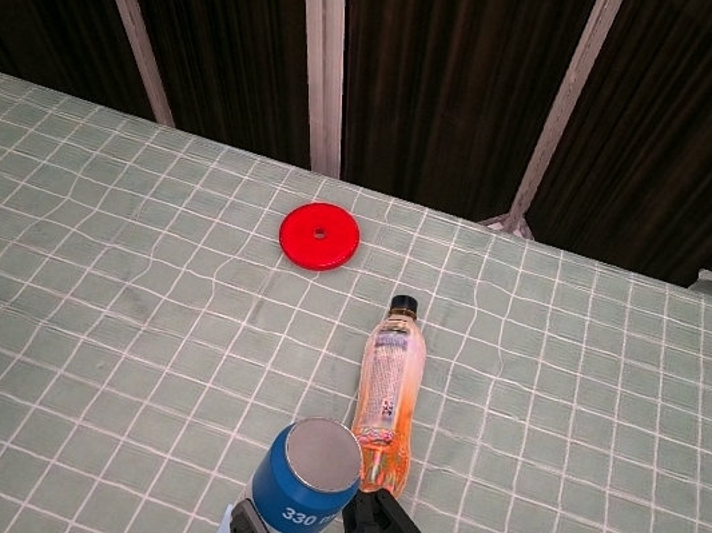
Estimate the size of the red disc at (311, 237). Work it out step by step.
True size ≈ 9.6 cm
Opposite edges: (279, 237), (359, 237)
Apparent size = 359 - 279 = 80 px
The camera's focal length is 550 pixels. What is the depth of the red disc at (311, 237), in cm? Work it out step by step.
Depth = focal length · true size / apparent size = 550 · 9.6 / 80 = 66.0 cm
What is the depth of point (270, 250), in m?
0.674
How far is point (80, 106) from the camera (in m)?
0.762
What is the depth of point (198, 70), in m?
1.058
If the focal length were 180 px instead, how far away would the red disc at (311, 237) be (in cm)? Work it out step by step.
Depth = focal length · true size / apparent size = 180 · 9.6 / 80 = 21.6 cm
